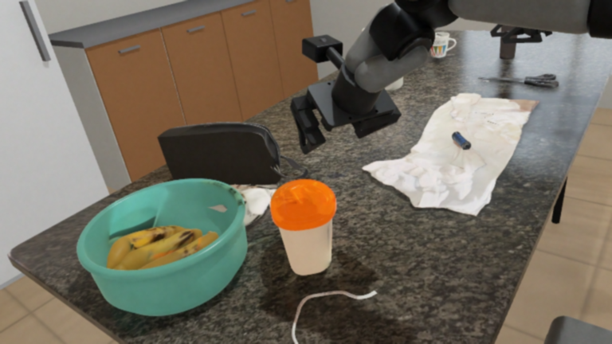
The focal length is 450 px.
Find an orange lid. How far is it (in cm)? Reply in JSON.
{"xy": [297, 205], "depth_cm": 68.2}
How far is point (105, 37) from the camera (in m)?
2.232
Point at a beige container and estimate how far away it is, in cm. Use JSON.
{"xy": [308, 252], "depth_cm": 66.7}
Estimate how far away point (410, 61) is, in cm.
48.2
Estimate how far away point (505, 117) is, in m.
1.100
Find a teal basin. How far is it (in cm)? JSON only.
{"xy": [178, 208], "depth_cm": 83.2}
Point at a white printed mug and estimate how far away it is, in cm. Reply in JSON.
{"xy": [437, 47], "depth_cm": 159.1}
